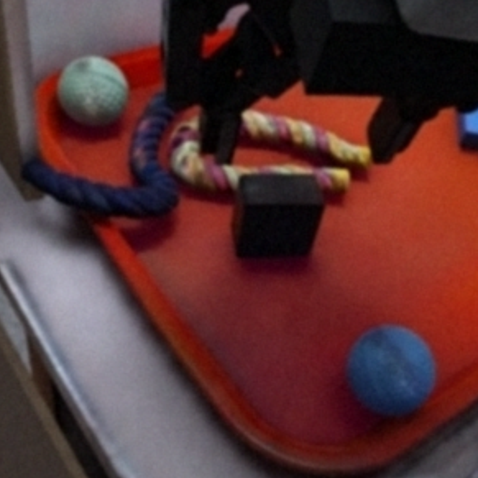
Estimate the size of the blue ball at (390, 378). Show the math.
Actual span ≈ 3.9 cm
Edges: (390, 325), (390, 415)
Span in pixels = 415 - 325 = 90 px
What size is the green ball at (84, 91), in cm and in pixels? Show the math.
Actual span ≈ 3.9 cm
Edges: (57, 91), (128, 91)
Span in pixels = 128 - 57 = 71 px
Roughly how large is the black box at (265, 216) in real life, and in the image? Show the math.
Actual span ≈ 4.8 cm
Edges: (231, 216), (321, 216)
Span in pixels = 321 - 231 = 90 px
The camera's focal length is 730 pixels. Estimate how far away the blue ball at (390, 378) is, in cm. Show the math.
Depth = focal length × actual span / span in pixels = 730 × 3.9 / 90 = 31.6 cm
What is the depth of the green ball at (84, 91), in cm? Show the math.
Depth = focal length × actual span / span in pixels = 730 × 3.9 / 71 = 40.1 cm
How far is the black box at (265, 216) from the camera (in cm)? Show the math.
Depth = focal length × actual span / span in pixels = 730 × 4.8 / 90 = 38.9 cm
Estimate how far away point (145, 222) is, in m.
0.396
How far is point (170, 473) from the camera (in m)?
0.312
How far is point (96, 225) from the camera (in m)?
0.368
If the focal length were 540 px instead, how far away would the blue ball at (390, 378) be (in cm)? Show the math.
Depth = focal length × actual span / span in pixels = 540 × 3.9 / 90 = 23.4 cm
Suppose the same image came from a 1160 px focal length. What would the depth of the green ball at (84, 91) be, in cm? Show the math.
Depth = focal length × actual span / span in pixels = 1160 × 3.9 / 71 = 63.7 cm
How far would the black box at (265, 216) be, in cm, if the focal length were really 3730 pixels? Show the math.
Depth = focal length × actual span / span in pixels = 3730 × 4.8 / 90 = 198.9 cm
